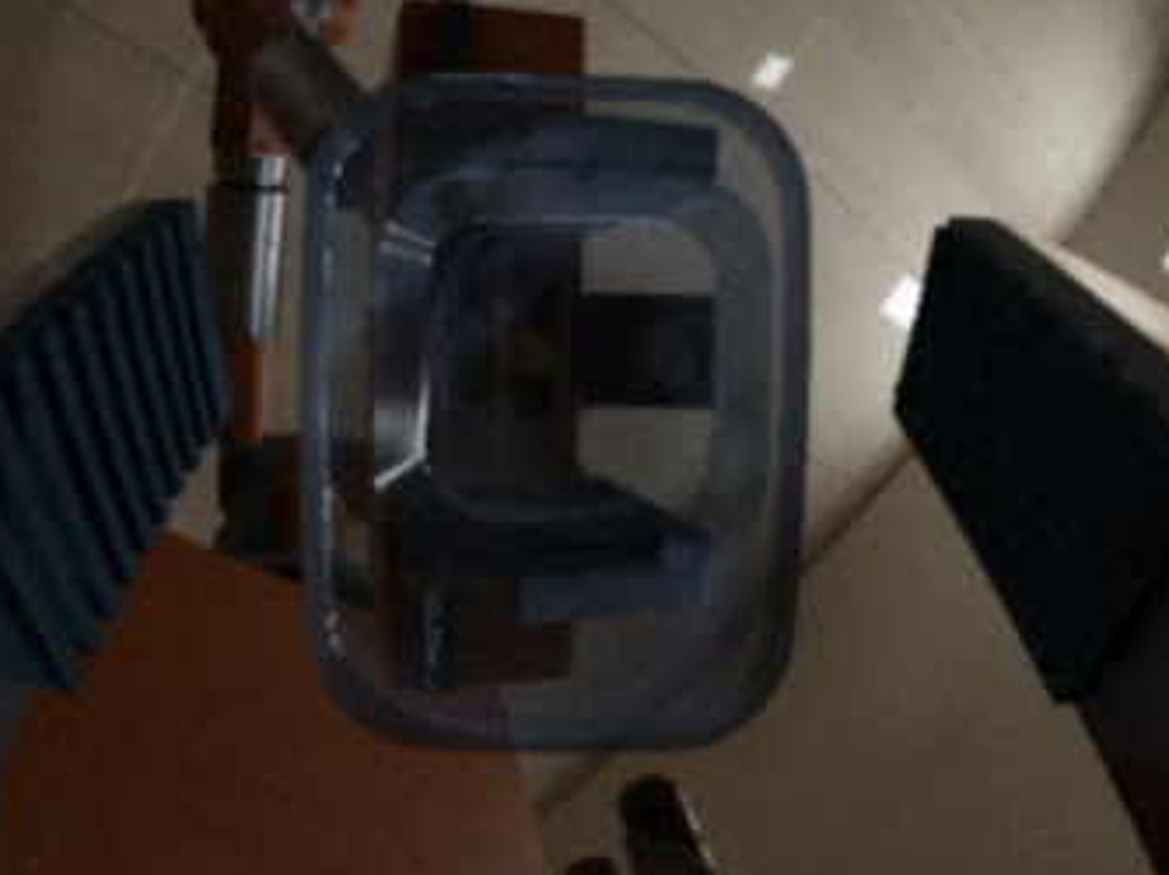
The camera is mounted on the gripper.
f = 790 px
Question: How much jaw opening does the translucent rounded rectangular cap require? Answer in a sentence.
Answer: The physical width of the translucent rounded rectangular cap comes out to 2.1 inches.

